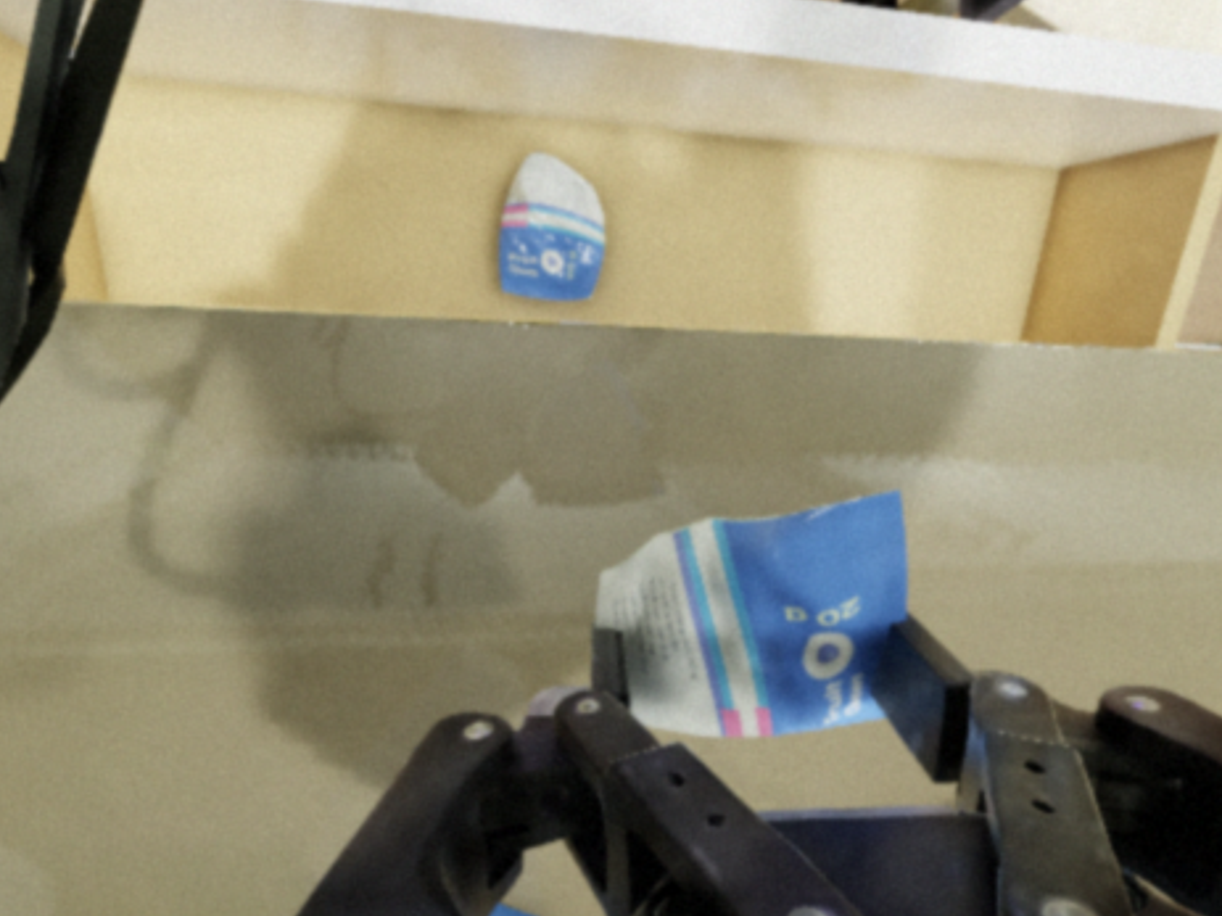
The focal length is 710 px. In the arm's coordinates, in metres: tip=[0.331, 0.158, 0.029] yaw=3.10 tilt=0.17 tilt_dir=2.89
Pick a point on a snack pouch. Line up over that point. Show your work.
Snack pouch: at (555, 204)
Going straight down, the gripper lands at: (644, 518)
Gap right in the picture ≈ -0.009 m
Gap up in the picture ≈ 0.125 m
Picture right, in the arm's axes = (cos(yaw), sin(yaw)) = (cos(3.10), sin(3.10)) = (-0.999, 0.042)
Picture up, in the arm's axes = (-sin(yaw), cos(yaw)) = (-0.042, -0.999)
Move = gap right · picture right + gap up · picture up = -0.009 · (-0.999, 0.042) + 0.125 · (-0.042, -0.999) = (0.004, -0.125) m
Target = tip + move = (0.331, 0.158) + (0.004, -0.125) = (0.335, 0.033) m
Distance to move = √(0.004² + (-0.125)²) = 0.125 m
Already lined up (within 0.02 m)? 0.125 ≥ 0.02, so no
